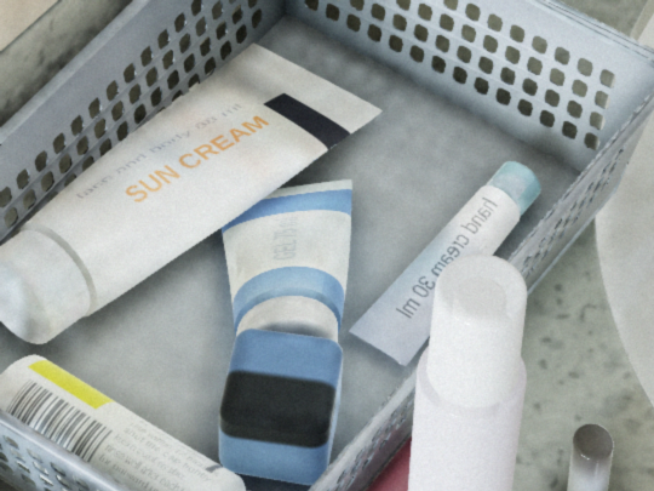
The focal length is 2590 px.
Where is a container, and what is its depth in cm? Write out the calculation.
Position in the image: (302, 400)
Opposite edges: (267, 478), (291, 333)
Size in the image = √((291 - 267)² + (478 - 333)²) = 147 px
Actual size ≈ 4.4 cm
Distance from the camera = focal length · actual size / size in the image = 2590 · 4.4 / 147 = 77.5 cm
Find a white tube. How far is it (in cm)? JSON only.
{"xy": [248, 96], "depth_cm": 85.6}
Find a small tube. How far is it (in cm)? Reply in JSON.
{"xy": [503, 201], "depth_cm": 82.6}
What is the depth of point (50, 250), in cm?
78.7
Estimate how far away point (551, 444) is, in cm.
79.4
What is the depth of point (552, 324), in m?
0.822
